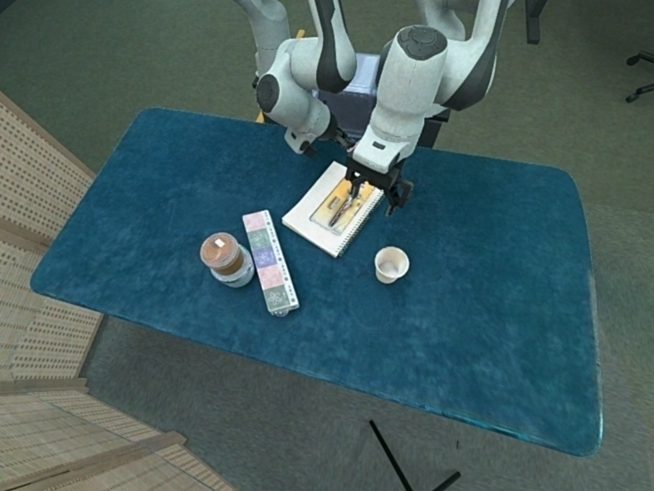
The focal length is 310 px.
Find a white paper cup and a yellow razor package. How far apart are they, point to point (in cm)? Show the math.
White paper cup: pixel (392, 264), depth ≈ 75.6 cm
Yellow razor package: pixel (334, 214), depth ≈ 82.6 cm
Difference in the image plane ≈ 18.8 cm
Depth difference = 82.6 - 75.6 = 7.0 cm
Total distance = √(difference in the image plane² + depth difference²) = √(18.8² + 7.0²) = 20.1 cm
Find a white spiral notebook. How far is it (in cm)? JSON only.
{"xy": [305, 208], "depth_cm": 85.1}
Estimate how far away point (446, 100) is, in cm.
51.9
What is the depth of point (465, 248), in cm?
77.2
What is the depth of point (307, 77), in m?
0.620
